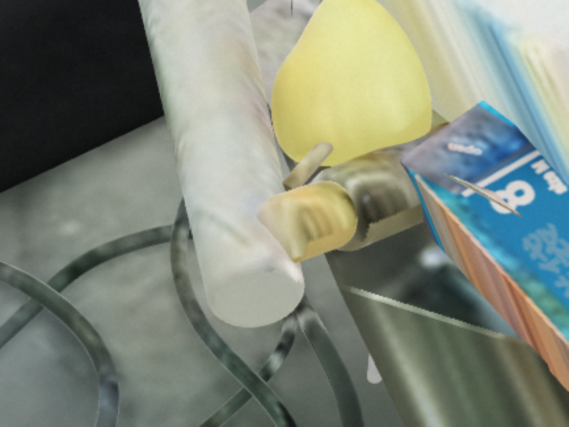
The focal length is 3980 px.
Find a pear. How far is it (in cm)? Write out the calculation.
Position in the image: (342, 45)
Opposite edges: (271, 97), (415, 50)
Span in pixels = √((415 − 271)² + (97 − 50)²) = 151 px
Real span ≈ 6.2 cm
Distance = focal length × real span / span in pixels = 3980 × 6.2 / 151 = 163.4 cm
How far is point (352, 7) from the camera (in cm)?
161.9
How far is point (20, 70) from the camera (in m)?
1.849
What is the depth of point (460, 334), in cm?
156.6
